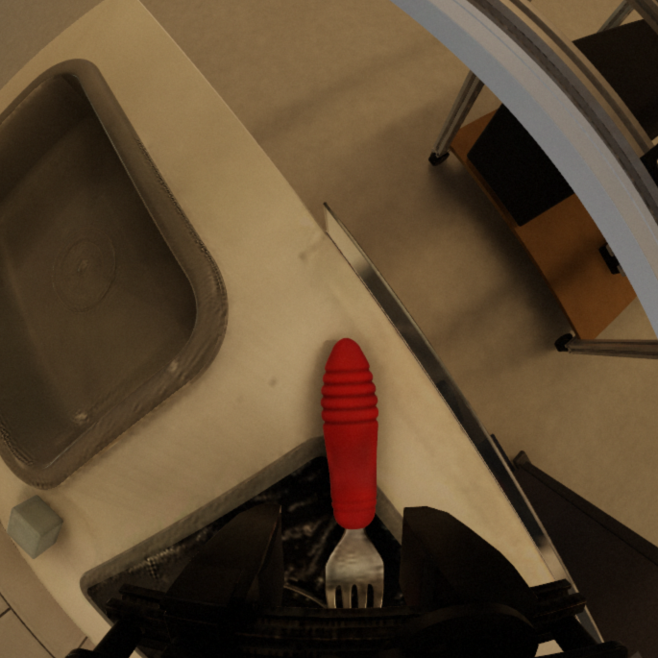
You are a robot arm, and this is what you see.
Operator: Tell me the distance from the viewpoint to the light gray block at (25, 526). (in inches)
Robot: The camera is 5.6 inches from the light gray block at (25, 526).
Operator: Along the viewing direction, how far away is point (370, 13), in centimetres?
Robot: Point (370, 13) sits about 71.0 centimetres away.
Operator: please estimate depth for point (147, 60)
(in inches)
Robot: 6.7 inches, roughly.
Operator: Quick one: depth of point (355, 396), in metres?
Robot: 0.146 metres.
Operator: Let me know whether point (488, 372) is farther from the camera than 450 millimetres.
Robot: yes
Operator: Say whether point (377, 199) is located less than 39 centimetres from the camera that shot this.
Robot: no
